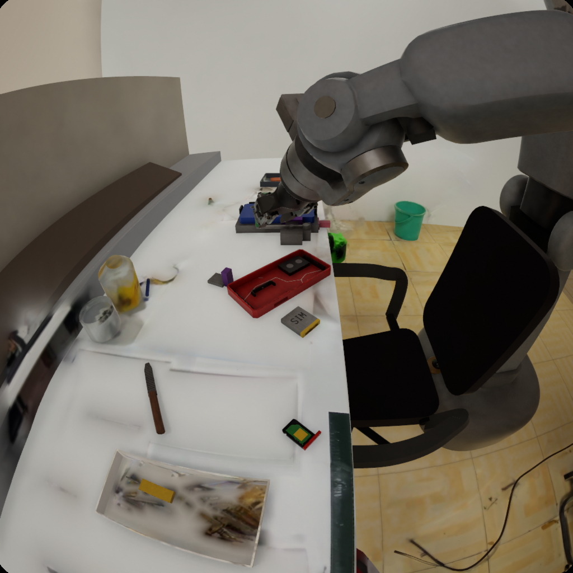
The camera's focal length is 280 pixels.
Along the viewing direction, how far away is the black cable seen at (413, 557)?

500 mm

How much farther into the scene does the green bucket seen at (403, 224) lie than the tool box seen at (219, 530)?

1736 mm

Now find how far the black cable seen at (413, 557) is from the tool box seen at (219, 530).

843 mm

depth check: the black chair seen at (474, 337) vs the bottle seen at (123, 296), which is farther

the black chair

Let me know the depth of the red phone case seen at (290, 269).

494 mm

I'd like the distance from the camera to the cup seen at (98, 320).

352 mm

Depth reading at the spot at (130, 522)?

177 mm

Based on this photo, what's the distance between the spot at (292, 273) and the green bucket seen at (403, 224)?

1736 mm

